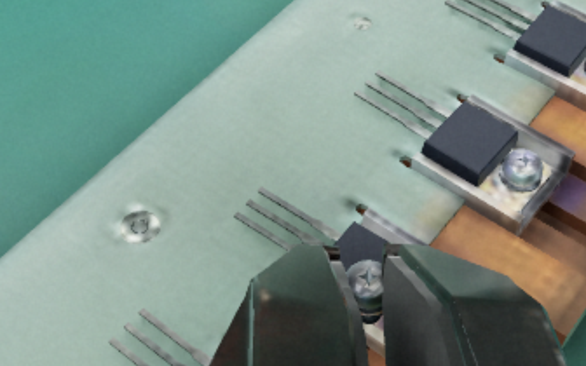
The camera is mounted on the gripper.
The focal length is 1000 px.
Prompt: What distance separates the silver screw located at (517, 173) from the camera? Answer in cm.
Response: 13.3 centimetres

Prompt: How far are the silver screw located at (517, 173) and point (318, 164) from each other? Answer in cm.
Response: 2.6 centimetres

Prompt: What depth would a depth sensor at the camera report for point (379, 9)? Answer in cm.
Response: 15.5 centimetres

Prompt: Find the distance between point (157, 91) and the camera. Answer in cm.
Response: 15.4 centimetres

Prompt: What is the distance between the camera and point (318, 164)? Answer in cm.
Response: 13.6 centimetres

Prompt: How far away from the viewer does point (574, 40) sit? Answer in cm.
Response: 14.8 centimetres

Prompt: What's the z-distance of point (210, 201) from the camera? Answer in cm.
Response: 13.2 centimetres

